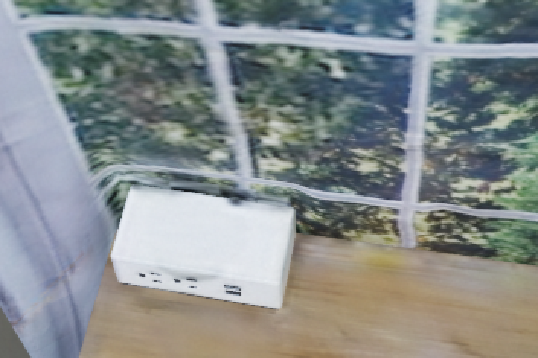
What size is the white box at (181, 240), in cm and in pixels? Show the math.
Actual span: about 14.4 cm
Edge pixels: (117, 230), (290, 259)
Span in pixels = sqrt((290 - 117)^2 + (259 - 230)^2) = 175 px
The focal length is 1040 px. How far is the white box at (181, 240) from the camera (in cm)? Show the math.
Depth = focal length * actual span / span in pixels = 1040 * 14.4 / 175 = 85.6 cm
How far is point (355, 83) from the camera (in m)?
0.674
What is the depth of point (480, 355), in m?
0.818
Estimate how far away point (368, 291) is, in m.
0.856
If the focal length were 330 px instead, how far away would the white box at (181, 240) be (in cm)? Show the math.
Depth = focal length * actual span / span in pixels = 330 * 14.4 / 175 = 27.2 cm
